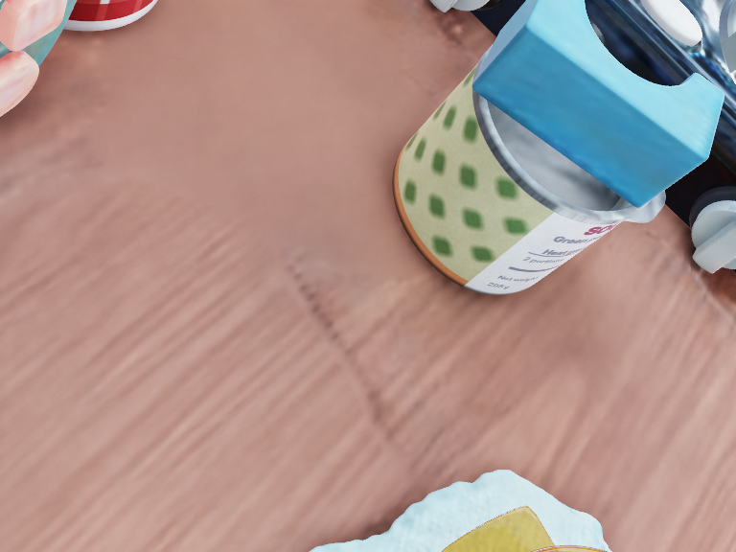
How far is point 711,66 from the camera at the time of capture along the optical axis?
0.35 metres

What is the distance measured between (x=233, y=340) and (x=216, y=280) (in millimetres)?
19

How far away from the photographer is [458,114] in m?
0.28

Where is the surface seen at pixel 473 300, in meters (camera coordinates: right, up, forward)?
(0.035, -0.008, 0.306)

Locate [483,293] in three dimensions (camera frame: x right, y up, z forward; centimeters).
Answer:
(3.9, -0.6, 30.7)

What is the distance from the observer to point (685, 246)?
1.192 ft

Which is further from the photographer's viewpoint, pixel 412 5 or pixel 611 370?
pixel 412 5

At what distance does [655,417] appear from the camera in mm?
319

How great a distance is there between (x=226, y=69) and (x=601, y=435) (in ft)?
0.57

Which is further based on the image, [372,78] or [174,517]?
[372,78]

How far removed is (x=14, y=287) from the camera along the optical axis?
0.24 metres

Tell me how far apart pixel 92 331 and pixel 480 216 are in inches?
4.59

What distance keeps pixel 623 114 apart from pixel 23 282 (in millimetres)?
167

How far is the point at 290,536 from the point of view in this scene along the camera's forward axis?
0.25 meters

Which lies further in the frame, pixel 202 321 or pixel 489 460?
pixel 489 460

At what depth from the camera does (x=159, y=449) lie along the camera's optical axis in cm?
24.1

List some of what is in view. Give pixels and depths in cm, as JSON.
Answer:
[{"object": "blue arch block", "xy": [658, 133], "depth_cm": 24.9}]

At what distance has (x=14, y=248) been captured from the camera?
246 millimetres
